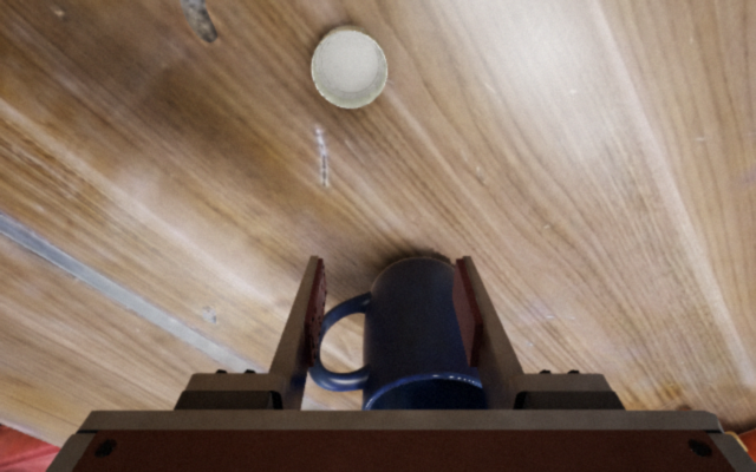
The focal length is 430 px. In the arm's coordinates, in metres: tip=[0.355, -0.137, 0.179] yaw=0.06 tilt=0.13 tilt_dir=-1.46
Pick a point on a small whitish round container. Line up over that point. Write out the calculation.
Small whitish round container: pixel (358, 63)
Spot straight below the gripper: (385, 170)
Offset right in the picture ≈ -0.014 m
Offset up in the picture ≈ 0.065 m
Picture right, in the arm's axes = (cos(yaw), sin(yaw)) = (cos(0.06), sin(0.06)) = (0.998, 0.060)
Picture up, in the arm's axes = (-sin(yaw), cos(yaw)) = (-0.060, 0.998)
Move = offset right · picture right + offset up · picture up = -0.014 · (0.998, 0.060) + 0.065 · (-0.060, 0.998) = (-0.018, 0.064) m
New position = tip + move = (0.355, -0.137) + (-0.018, 0.064) = (0.337, -0.073) m
Distance to move = √((-0.018)² + 0.064²) = 0.066 m
Already lined up (within 0.02 m)? 0.066 ≥ 0.02, so no
